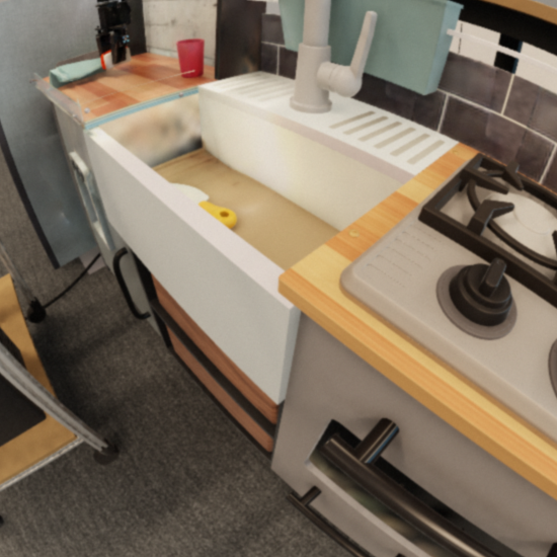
[request] Distance of the point at <80, 373> from the lens? No need to be exact. Write numbers in words.
[reply] Sixty-six centimetres.
[request] Distance of the pinkish red cup at <194, 49> from the lens? No need to be exact. Write numbers in words.
[reply] Forty centimetres.
[request] Distance of the mint green folded cloth at <61, 74> from the lens? No need to be exact. Write numbers in words.
[reply] Forty-one centimetres.
[request] Distance of the point at <362, 385> from the lens? No need to be exact. Write numbers in words.
[reply] Nineteen centimetres.
[request] Distance of the tap lever at <347, 75> from the lens? No need to be exact. Write numbers in words.
[reply] Twenty-nine centimetres.
[request] Distance of the knob at <490, 300> from the lens? No need to be exact. Write numbers in words.
[reply] Fourteen centimetres.
[request] How far off is the point at <65, 455> from whoever took this picture? No need to be exact. Write numbers in words.
[reply] Fifty-four centimetres.
